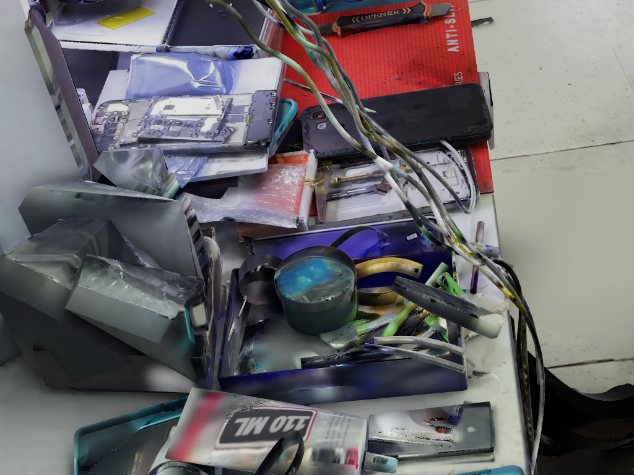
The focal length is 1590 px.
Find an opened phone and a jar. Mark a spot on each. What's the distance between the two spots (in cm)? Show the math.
Opened phone: at (119, 129), depth ≈ 138.4 cm
Jar: at (330, 278), depth ≈ 122.4 cm
Gap across the image ≈ 22.2 cm
Depth gap = 138.4 − 122.4 = 16.0 cm
Distance = √(gap across the image² + depth gap²) = √(22.2² + 16.0²) = 27.4 cm
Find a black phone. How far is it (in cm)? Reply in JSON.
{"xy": [431, 105], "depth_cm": 142.0}
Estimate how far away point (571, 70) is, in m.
2.711
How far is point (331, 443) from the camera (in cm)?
112.2
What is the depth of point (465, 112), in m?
1.405
